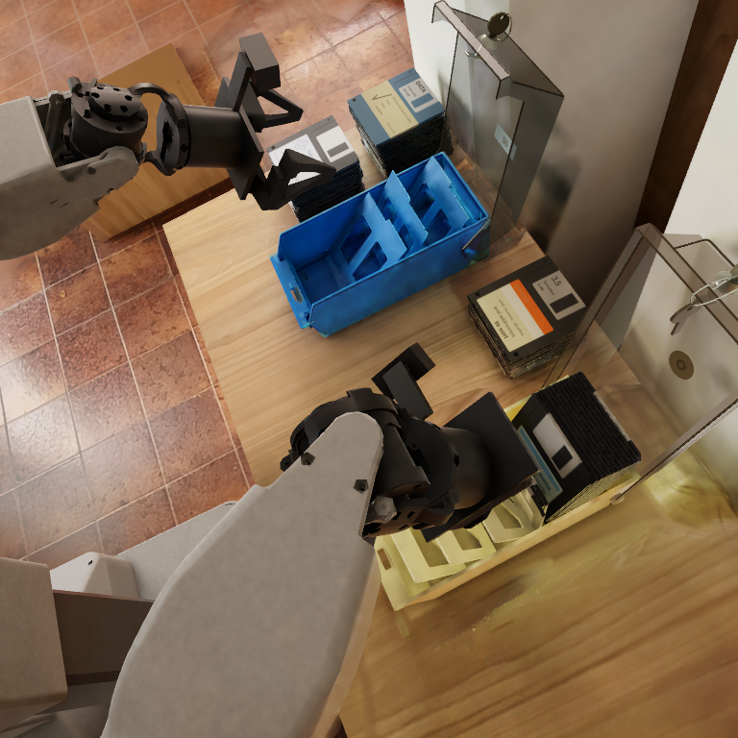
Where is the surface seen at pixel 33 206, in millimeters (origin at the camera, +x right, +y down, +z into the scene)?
(-288, -140, 514)

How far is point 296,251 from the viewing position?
0.741 m

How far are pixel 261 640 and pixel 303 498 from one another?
64 mm

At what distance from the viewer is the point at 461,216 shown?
0.660 meters

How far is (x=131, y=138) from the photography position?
518 mm

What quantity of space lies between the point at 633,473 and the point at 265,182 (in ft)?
1.465

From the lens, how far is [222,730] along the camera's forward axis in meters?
0.245

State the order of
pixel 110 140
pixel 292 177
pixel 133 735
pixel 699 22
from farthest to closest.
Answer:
pixel 699 22 → pixel 292 177 → pixel 110 140 → pixel 133 735

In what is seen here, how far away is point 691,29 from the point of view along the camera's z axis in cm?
71.4

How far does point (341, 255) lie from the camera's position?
734mm

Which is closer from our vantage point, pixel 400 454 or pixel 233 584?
pixel 233 584

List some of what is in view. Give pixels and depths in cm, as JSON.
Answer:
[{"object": "blue plastic crate", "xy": [329, 261], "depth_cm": 75.2}]

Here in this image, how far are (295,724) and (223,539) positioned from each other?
8.3cm

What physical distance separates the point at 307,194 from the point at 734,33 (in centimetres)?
52.4

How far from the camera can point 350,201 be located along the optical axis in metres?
0.707

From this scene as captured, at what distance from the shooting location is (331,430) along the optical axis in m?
0.301

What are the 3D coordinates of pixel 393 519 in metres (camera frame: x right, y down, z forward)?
(0.013, 0.079, 0.314)
